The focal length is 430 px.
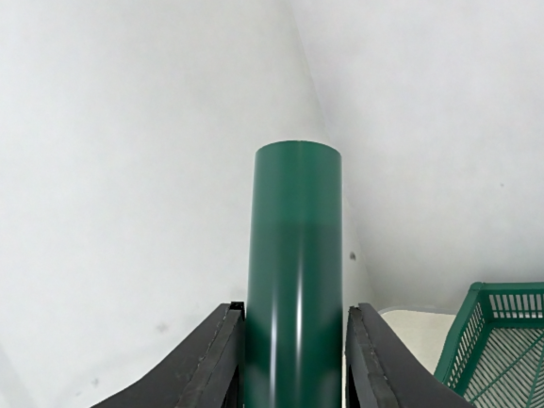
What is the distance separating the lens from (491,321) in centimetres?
57.9

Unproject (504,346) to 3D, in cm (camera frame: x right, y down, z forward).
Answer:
(31.8, 20.8, 52.3)

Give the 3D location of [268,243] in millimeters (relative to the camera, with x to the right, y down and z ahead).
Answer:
(-1, 8, 86)

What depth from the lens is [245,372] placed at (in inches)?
3.32

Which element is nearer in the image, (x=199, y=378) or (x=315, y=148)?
(x=199, y=378)

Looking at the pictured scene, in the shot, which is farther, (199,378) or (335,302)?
(335,302)

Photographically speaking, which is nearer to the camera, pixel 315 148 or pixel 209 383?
pixel 209 383

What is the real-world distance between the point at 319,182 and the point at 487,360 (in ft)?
1.83

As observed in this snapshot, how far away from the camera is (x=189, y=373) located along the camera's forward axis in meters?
0.06

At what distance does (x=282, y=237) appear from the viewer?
85 mm

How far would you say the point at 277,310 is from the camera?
3.21 inches

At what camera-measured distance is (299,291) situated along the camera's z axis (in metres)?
0.08

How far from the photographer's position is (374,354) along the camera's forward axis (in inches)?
2.58

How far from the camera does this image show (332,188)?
0.297ft

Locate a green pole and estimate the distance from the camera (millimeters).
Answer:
(290, 308), 81 millimeters
